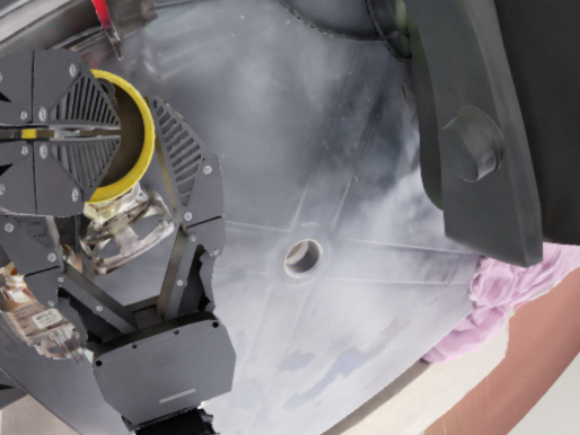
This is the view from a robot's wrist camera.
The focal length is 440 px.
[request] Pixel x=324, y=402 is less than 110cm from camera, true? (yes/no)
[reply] yes
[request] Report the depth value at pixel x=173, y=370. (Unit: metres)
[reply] 0.236m
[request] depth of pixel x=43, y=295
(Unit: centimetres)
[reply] 21.1cm
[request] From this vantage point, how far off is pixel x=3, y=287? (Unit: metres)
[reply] 0.297m
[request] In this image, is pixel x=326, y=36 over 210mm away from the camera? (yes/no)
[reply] yes
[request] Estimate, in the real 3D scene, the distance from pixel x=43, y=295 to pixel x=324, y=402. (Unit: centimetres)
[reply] 51.8cm
